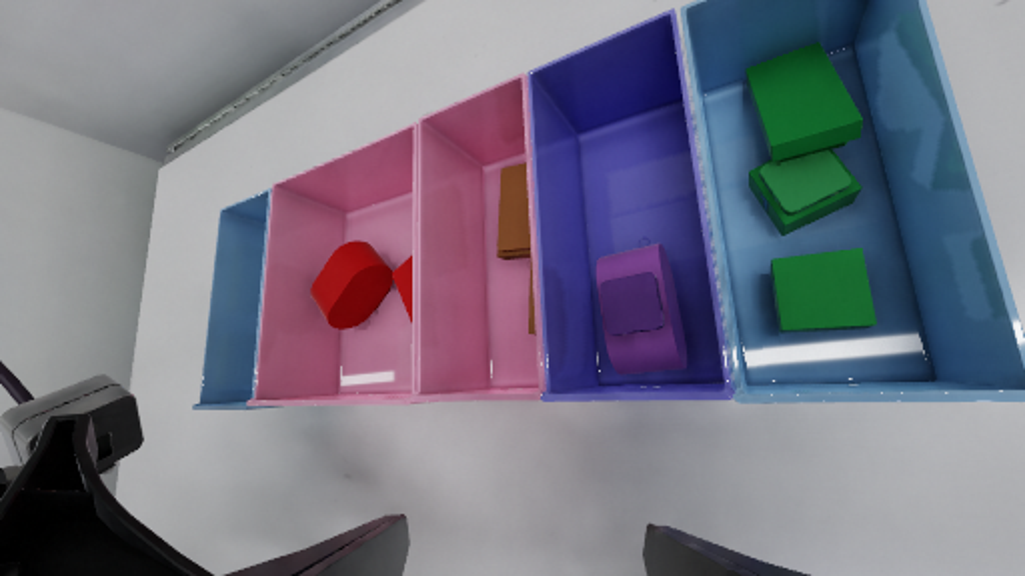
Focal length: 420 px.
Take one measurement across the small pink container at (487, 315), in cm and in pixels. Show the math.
Actual size ≈ 17.8 cm
Edges: (469, 96), (478, 399)
Apparent size = √((478 - 469)² + (399 - 96)²) = 303 px
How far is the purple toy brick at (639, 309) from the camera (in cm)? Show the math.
Actual size ≈ 6.0 cm
Edges: (628, 250), (651, 371)
Apparent size = √((651 - 628)² + (371 - 250)²) = 123 px
Distance from the camera = focal length · actual size / apparent size = 420 · 6.0 / 123 = 20.5 cm
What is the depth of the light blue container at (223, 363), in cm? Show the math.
Actual size ≈ 17.4 cm
Edges: (227, 206), (237, 409)
Apparent size = √((237 - 227)² + (409 - 206)²) = 203 px
Distance from the camera = focal length · actual size / apparent size = 420 · 17.4 / 203 = 36.0 cm
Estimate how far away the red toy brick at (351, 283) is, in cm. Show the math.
Actual size ≈ 6.0 cm
Edges: (322, 313), (380, 256)
Apparent size = √((380 - 322)² + (313 - 256)²) = 81 px
Distance from the camera = focal length · actual size / apparent size = 420 · 6.0 / 81 = 31.1 cm
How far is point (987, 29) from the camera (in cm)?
18.5
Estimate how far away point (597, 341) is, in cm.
24.4
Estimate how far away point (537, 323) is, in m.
0.191
